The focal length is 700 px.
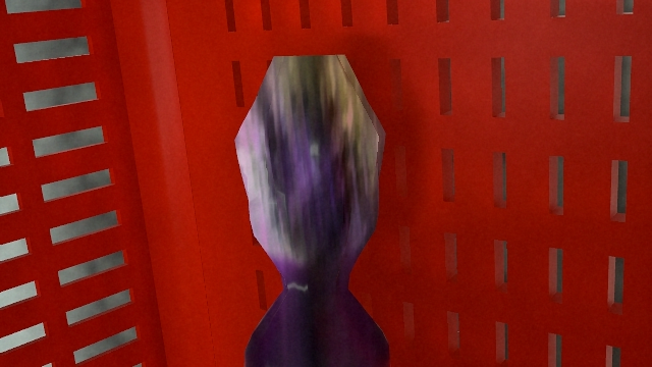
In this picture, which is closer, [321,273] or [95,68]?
[321,273]

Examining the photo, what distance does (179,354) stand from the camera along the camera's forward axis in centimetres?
13.4

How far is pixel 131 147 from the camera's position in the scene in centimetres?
12.2

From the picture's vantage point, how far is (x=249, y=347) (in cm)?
9.0

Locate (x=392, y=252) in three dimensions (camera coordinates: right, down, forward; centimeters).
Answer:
(1.0, 1.0, 10.2)

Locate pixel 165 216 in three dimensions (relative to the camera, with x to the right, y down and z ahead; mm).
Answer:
(-29, 6, 127)

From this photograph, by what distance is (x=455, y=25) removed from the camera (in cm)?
8.8

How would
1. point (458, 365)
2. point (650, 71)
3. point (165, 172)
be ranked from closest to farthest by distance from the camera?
point (650, 71) < point (458, 365) < point (165, 172)

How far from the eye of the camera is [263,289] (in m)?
0.123

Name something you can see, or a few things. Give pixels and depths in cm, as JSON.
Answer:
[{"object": "purple wrapped candy", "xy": [311, 148], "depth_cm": 8.3}]

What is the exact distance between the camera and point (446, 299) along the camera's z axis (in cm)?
9.9

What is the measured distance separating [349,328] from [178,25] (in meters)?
0.059

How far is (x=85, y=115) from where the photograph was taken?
11.5 cm

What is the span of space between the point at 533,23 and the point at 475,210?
0.083 ft

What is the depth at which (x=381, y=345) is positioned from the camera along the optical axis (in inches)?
3.52

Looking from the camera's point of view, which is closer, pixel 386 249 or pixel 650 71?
pixel 650 71

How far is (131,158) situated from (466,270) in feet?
0.201

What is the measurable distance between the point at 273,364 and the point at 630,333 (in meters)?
0.044
